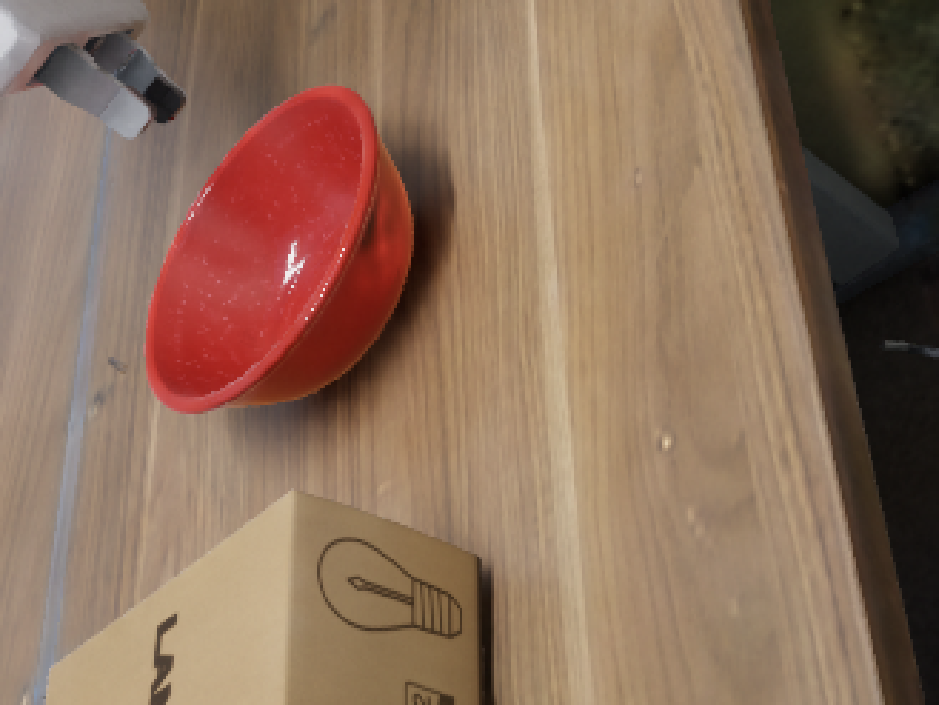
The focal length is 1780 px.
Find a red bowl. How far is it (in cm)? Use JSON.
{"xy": [229, 281], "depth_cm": 86.0}
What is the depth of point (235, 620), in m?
0.602
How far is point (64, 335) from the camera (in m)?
1.051
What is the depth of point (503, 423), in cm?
69.5
